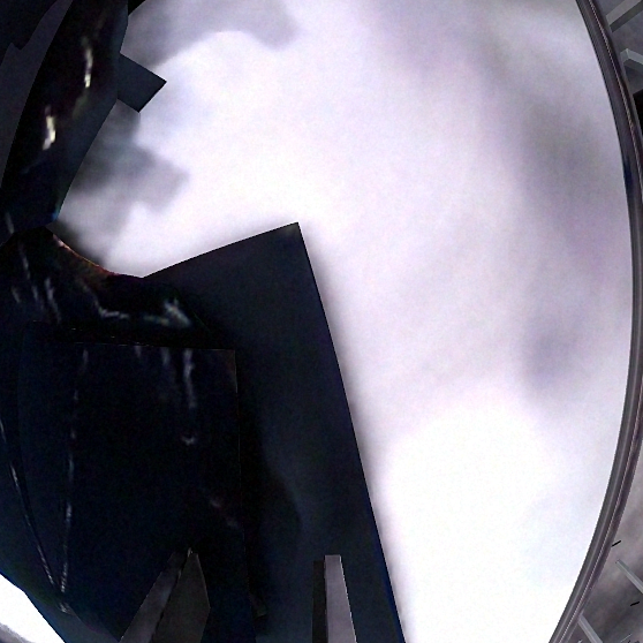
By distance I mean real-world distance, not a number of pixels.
Q1. I'm wondering how far point (54, 172) is from point (115, 500). Spell it out.
A1. Ninety-five millimetres

Q2. Tell me how far into the scene point (330, 368) sits, measured from the camera. Spell it out.
A2. One hundred five millimetres

Q3. Work out how far point (273, 541) is from the camera's viewpoint. Spell it out.
A3. One hundred ten millimetres

Q4. Does point (168, 458) lie beyond 40 millimetres of the camera? Return a boolean.
A4. True

Q5. How far is point (114, 529) from me, looking through this camera? Spell it out.
A5. Ninety-one millimetres

Q6. Where along the depth axis is point (115, 500), counting from the camera? Spell it out.
A6. Ninety millimetres

Q7. How far does point (54, 172) lie from the point of view of this shot? Spell it out.
A7. Eighty-one millimetres

Q8. camera to point (37, 456) distance pls
Spell it out.
A8. Eighty-eight millimetres

